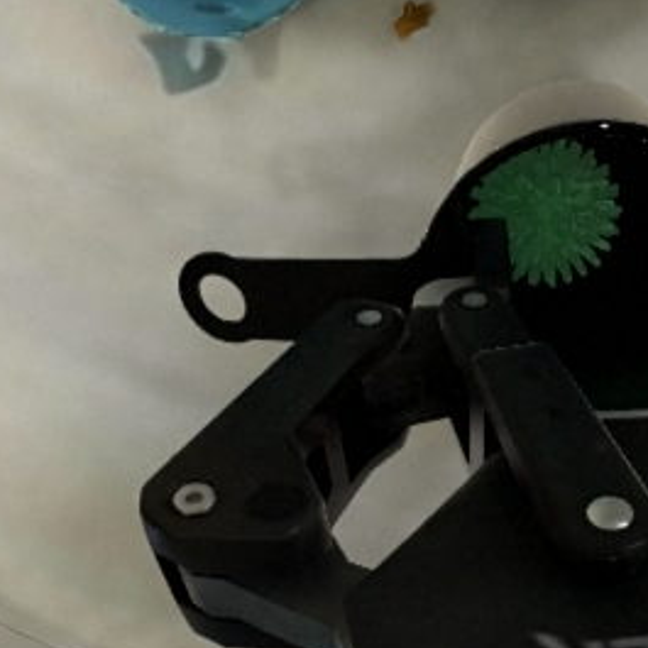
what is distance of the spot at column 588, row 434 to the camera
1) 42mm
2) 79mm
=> 2
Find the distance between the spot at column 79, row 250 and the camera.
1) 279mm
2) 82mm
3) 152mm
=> 1
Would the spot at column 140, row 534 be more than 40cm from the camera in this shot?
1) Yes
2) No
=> 2
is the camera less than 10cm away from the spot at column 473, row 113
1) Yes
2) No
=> 2
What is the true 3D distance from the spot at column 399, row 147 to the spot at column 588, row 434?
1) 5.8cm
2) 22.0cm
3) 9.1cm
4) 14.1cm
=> 2
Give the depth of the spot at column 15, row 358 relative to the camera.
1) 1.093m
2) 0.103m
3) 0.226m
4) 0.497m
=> 3
